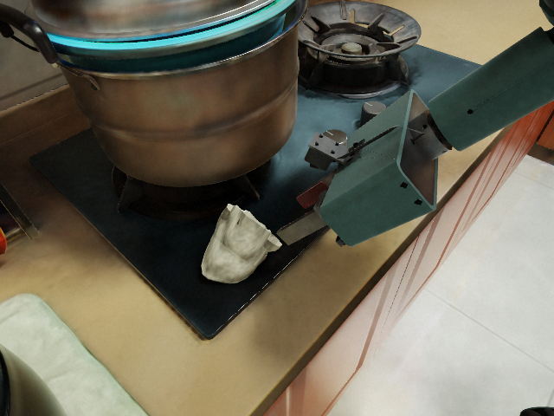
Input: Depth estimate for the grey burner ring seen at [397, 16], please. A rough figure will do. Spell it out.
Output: seventy-eight centimetres
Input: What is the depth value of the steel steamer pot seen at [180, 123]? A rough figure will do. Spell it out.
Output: thirty-eight centimetres
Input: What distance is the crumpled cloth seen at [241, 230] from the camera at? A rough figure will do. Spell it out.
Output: forty-three centimetres
